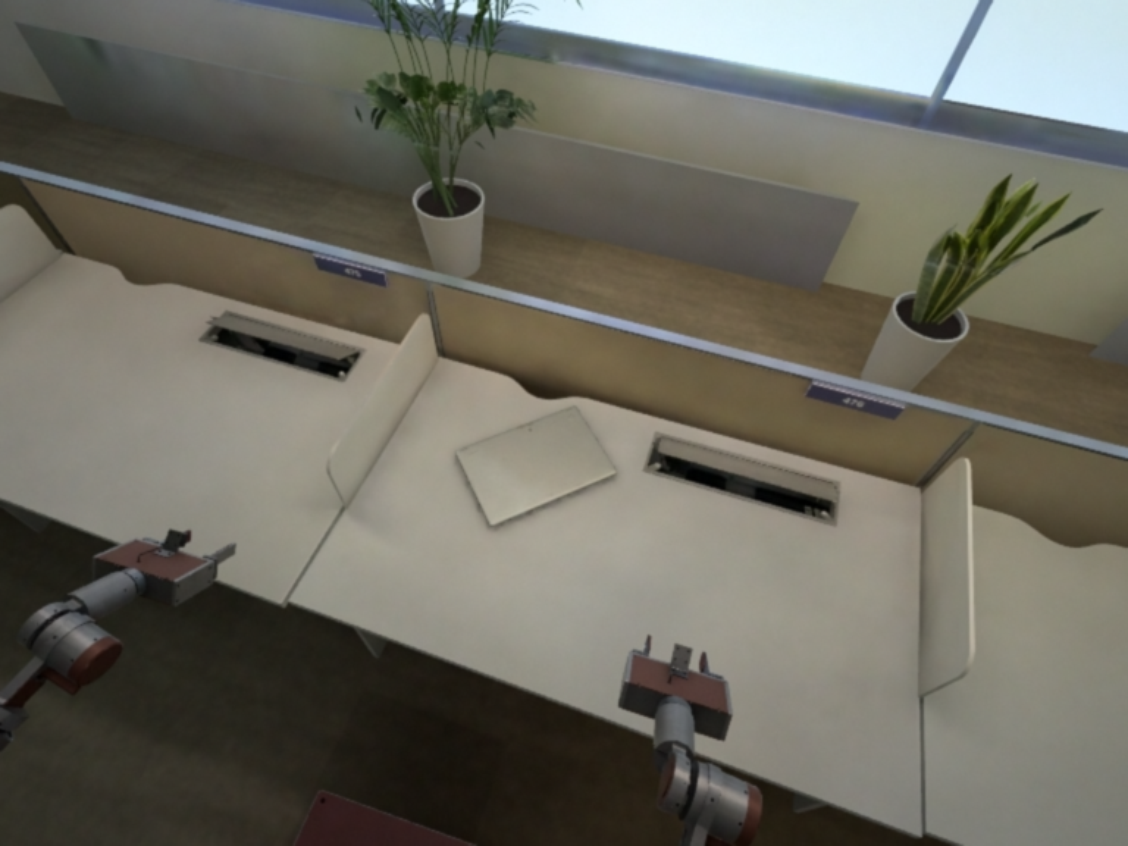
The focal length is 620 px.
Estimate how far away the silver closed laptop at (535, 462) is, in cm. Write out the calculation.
Real size: about 36.2 cm
Endpoints: (473, 489), (596, 437)
Size in the image = sqrt((596 - 473)^2 + (489 - 437)^2) = 134 px
Depth = focal length * real size / size in the image = 620 * 36.2 / 134 = 167.5 cm
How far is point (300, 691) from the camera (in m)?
2.002
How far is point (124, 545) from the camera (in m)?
1.031
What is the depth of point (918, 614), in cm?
145.1
